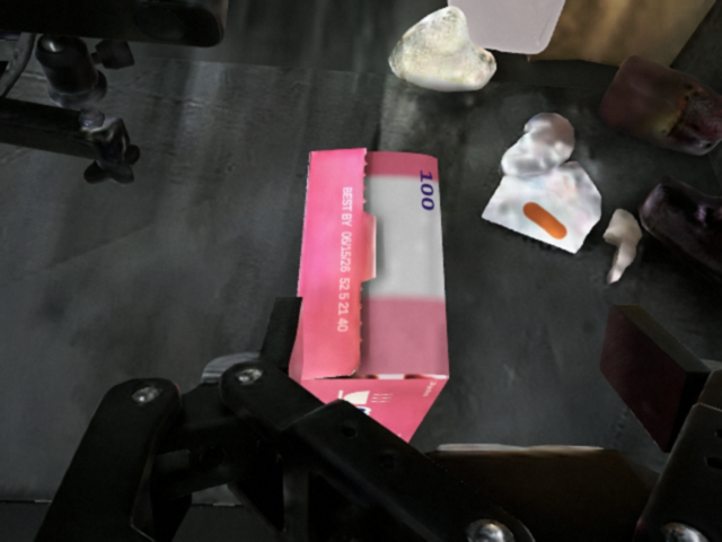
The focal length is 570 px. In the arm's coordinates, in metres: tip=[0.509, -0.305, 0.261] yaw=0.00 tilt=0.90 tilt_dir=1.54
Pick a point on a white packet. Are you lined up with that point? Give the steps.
White packet: at (535, 172)
Going straight down, the gripper lands at: (373, 461)
Offset right in the image ~ 0.137 m
Offset up in the image ~ 0.238 m
Image right, in the arm's axes = (cos(yaw), sin(yaw)) = (cos(0.00), sin(0.00)) = (1.000, 0.000)
Image up, in the arm's axes = (-sin(yaw), cos(yaw)) = (0.000, 1.000)
Move = offset right * image right + offset up * image up = 0.137 * (1.000, 0.000) + 0.238 * (0.000, 1.000) = (0.137, 0.238) m
New position = tip + move = (0.509, -0.305) + (0.137, 0.238) = (0.646, -0.067) m
Distance to move = sqrt(0.137**2 + 0.238**2) = 0.275 m
Lined up (within 0.02 m)? 0.275 >= 0.02, so no
